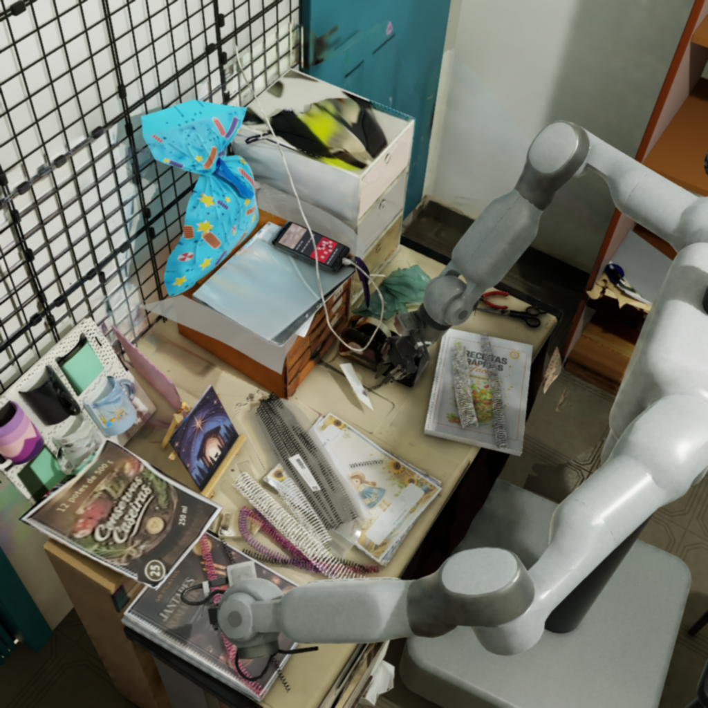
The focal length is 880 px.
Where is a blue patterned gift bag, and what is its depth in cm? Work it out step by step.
Pixel: (212, 225)
Endpoints: (191, 99), (215, 266)
Size in the image = √((215 - 191)² + (266 - 99)²) = 169 px
Physical size ≈ 35.2 cm
Distance = focal length × physical size / size in the image = 880 × 35.2 / 169 = 183.3 cm
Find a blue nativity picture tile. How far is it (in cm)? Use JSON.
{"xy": [216, 438], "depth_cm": 177.7}
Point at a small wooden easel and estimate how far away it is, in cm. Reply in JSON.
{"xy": [216, 477], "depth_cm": 177.4}
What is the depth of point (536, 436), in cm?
278.3
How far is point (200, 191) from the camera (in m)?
1.70
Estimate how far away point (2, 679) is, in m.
2.25
